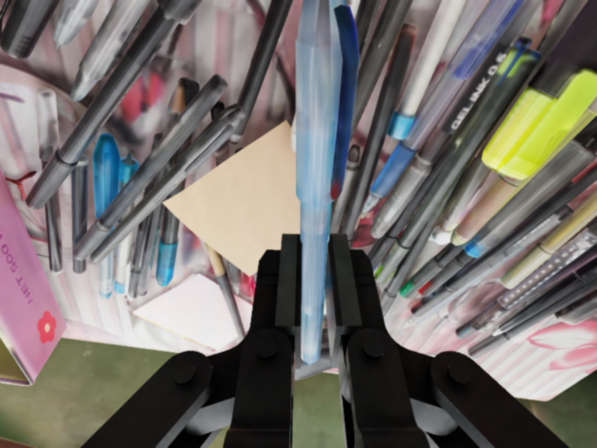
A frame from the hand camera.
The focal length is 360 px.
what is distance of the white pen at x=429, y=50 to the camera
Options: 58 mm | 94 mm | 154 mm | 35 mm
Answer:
154 mm
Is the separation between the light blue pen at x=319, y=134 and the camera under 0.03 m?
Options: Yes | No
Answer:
No
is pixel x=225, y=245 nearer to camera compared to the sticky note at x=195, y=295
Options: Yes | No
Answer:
Yes
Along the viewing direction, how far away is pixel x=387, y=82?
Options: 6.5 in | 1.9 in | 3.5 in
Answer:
6.5 in
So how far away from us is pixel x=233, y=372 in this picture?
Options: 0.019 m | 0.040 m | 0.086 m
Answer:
0.086 m
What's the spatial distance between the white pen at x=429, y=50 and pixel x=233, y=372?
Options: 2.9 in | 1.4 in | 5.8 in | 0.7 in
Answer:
5.8 in
